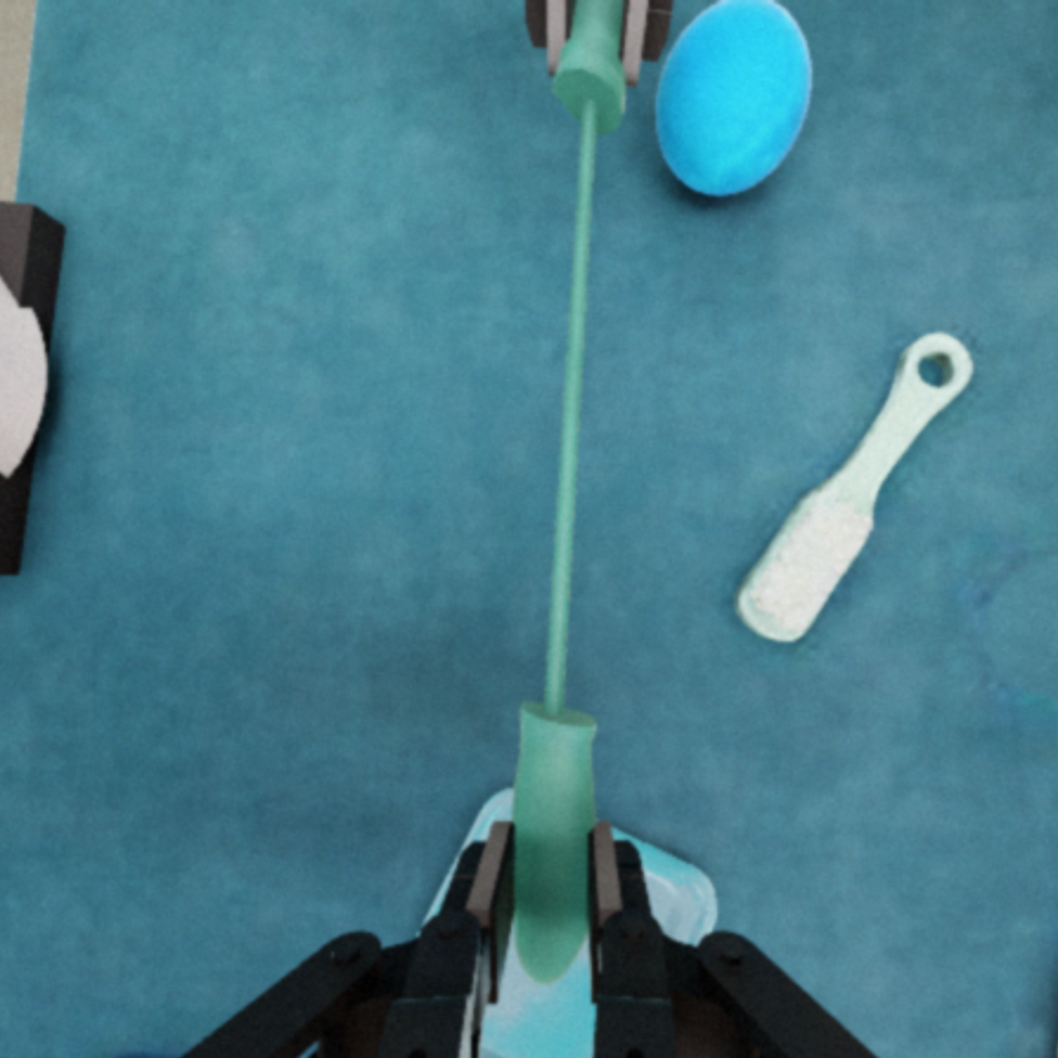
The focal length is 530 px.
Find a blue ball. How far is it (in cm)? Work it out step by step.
Position in the image: (715, 126)
Opposite edges: (655, 98), (809, 98)
Size in the image = 809 - 655 = 154 px
True size ≈ 6.1 cm
Depth = focal length × true size / size in the image = 530 × 6.1 / 154 = 21.0 cm
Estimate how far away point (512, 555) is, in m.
0.25
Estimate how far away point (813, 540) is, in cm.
22.9
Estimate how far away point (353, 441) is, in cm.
25.3
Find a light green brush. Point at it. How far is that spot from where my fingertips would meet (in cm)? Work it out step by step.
Where the fingertips would meet: at (551, 867), depth ≈ 14.4 cm
Light green brush: at (791, 583), depth ≈ 22.9 cm
Ahead = object depth - fingertip depth = 22.9 - 14.4 = 8.5 cm
Right of the fingertips ≈ 9.9 cm
Down from the fingertips ≈ -7.5 cm
Distance = √(ahead² + right² + down²) = √(8.5² + 9.9² + (-7.5)²) = 15.1 cm
